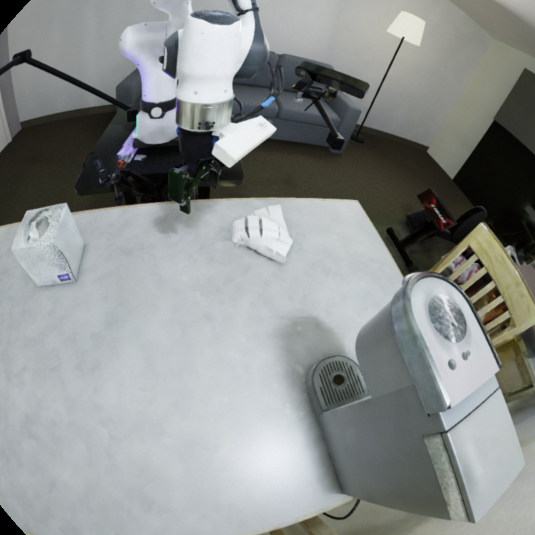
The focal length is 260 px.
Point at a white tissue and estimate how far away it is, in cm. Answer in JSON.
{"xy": [277, 227], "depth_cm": 60.7}
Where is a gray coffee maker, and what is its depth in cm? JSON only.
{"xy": [428, 399], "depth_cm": 19.2}
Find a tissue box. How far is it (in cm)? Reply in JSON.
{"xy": [44, 257], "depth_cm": 32.8}
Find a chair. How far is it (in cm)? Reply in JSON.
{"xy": [497, 254], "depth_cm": 76.8}
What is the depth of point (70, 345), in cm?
34.6
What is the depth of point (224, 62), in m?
0.255
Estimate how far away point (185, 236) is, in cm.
57.0
